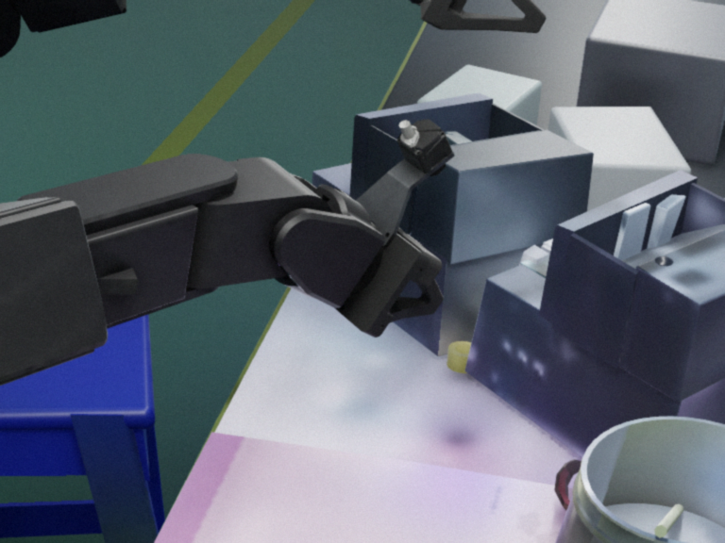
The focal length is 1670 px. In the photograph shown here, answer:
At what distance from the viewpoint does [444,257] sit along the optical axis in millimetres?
1202

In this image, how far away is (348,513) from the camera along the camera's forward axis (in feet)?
3.44

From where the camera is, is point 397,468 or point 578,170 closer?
point 397,468

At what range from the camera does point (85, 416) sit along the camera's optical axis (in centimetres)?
171.0

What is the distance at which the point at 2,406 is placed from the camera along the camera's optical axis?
170.6 centimetres

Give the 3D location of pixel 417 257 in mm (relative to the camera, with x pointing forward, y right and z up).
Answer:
(1085, 36, 9)

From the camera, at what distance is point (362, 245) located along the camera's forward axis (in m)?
1.07

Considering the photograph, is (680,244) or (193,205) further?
(680,244)

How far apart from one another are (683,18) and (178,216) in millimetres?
851

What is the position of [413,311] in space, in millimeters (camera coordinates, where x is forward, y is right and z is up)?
(1173, 35, -28)

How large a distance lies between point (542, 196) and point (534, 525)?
275 millimetres

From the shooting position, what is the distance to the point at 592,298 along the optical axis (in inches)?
42.64

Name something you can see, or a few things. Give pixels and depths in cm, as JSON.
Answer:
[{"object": "green stick", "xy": [664, 524], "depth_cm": 88.6}]

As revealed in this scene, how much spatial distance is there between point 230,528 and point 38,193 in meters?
0.24

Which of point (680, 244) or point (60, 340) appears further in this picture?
point (680, 244)

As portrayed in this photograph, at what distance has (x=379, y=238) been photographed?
1077mm

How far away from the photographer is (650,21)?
1655mm

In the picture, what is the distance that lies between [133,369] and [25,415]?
14.0cm
